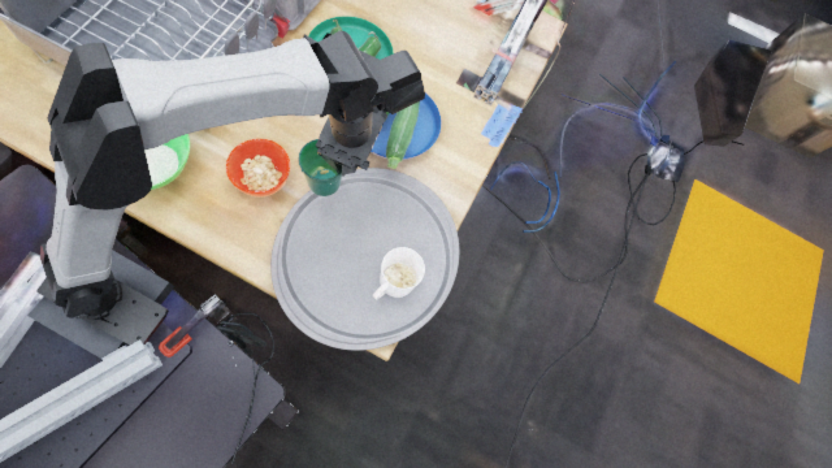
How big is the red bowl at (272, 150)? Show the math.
True span: about 11.0 cm
Opposite edges: (226, 167), (289, 167)
Span in pixels = 289 - 226 = 63 px
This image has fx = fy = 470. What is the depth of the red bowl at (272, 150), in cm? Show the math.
Depth = focal length * true span / span in pixels = 470 * 11.0 / 63 = 82.1 cm
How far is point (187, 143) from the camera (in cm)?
82.4
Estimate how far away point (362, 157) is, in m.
0.670
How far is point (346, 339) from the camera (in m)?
0.801
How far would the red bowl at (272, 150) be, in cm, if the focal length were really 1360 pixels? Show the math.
Depth = focal length * true span / span in pixels = 1360 * 11.0 / 63 = 237.5 cm
